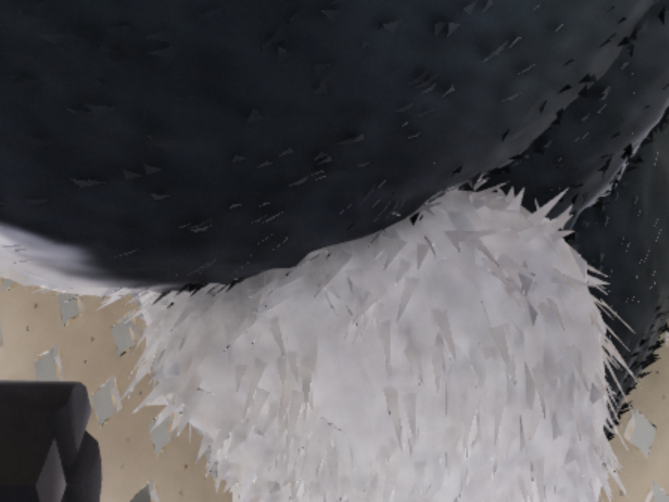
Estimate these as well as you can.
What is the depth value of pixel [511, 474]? 12.2cm
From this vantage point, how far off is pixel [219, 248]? 10.8cm
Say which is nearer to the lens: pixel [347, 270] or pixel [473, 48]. Pixel [473, 48]
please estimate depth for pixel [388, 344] 11.5cm
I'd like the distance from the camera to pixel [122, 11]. 8.3cm
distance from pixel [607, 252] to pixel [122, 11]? 9.3cm
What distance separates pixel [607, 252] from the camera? 15.5cm
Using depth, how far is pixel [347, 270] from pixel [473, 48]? 3.2cm
